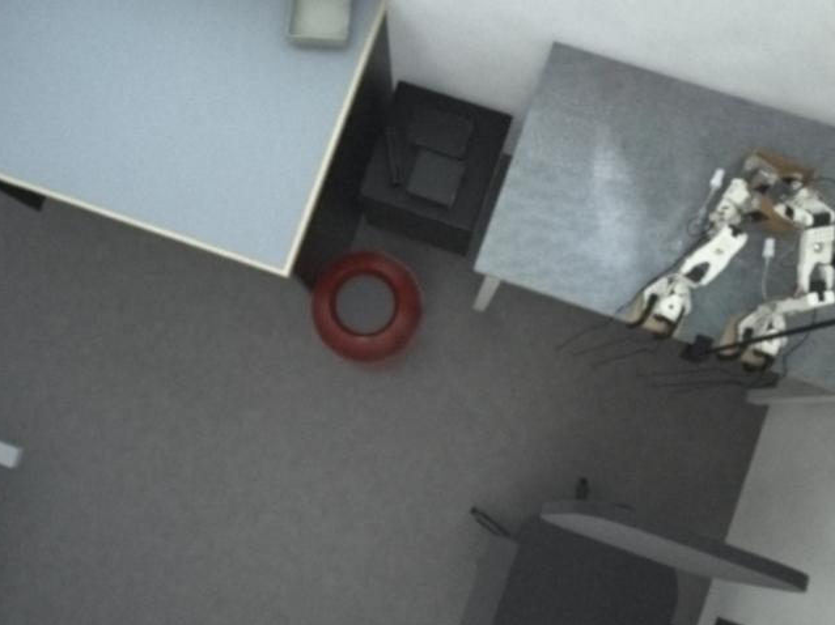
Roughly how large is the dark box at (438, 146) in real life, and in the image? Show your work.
Actual size ~ 47.5 cm
Edges: (408, 237), (455, 97)
Size in the image = sqrt((455 - 408)**2 + (237 - 97)**2) = 148 px
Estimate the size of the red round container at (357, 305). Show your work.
Actual size ~ 31.8 cm
Edges: (310, 312), (422, 312)
Size in the image = 422 - 310 = 112 px
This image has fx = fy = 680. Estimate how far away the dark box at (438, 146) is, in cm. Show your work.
Distance from the camera = focal length * actual size / size in the image = 680 * 47.5 / 148 = 218.2 cm
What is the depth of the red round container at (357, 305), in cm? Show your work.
Distance from the camera = focal length * actual size / size in the image = 680 * 31.8 / 112 = 193.1 cm
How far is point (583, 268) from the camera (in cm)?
165.6
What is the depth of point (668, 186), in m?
1.66
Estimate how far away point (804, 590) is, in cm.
125.9
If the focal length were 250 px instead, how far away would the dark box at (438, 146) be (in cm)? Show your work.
Distance from the camera = focal length * actual size / size in the image = 250 * 47.5 / 148 = 80.2 cm
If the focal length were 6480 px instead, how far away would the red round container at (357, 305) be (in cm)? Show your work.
Distance from the camera = focal length * actual size / size in the image = 6480 * 31.8 / 112 = 1839.9 cm
